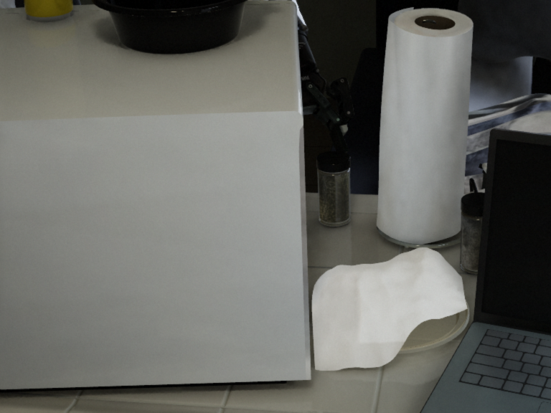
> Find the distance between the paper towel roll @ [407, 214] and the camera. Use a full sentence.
By my estimate, the paper towel roll @ [407, 214] is 5.1 feet from the camera.
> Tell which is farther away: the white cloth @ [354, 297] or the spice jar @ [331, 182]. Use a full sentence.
Looking at the white cloth @ [354, 297] and the spice jar @ [331, 182], the one further back is the spice jar.
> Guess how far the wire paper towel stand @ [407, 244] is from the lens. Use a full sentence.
Relative to the camera, the wire paper towel stand @ [407, 244] sits at a depth of 5.1 feet.
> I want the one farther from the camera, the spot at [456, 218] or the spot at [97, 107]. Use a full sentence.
Out of the spot at [456, 218] and the spot at [97, 107], the one further from the camera is the spot at [456, 218].
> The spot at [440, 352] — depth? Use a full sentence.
From where the picture was taken, the spot at [440, 352] is about 4.4 feet away.
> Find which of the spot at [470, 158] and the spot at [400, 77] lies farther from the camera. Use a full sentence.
As for the spot at [470, 158] and the spot at [400, 77], the farther away is the spot at [470, 158].
